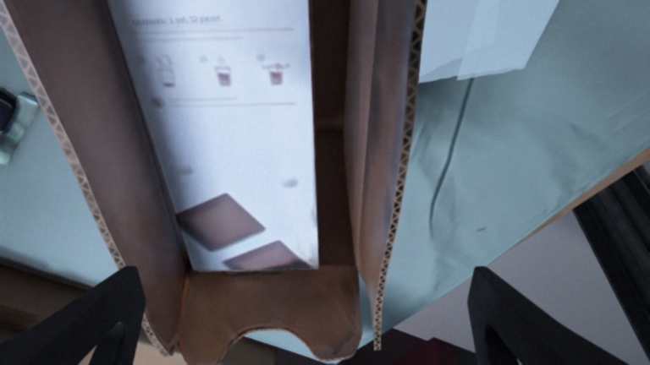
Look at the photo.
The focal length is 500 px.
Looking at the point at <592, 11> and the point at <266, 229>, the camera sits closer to the point at <266, 229>.
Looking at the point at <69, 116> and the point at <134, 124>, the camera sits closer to the point at <69, 116>.
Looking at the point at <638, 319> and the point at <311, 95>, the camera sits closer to the point at <311, 95>.
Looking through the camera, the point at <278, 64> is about nineteen centimetres away.
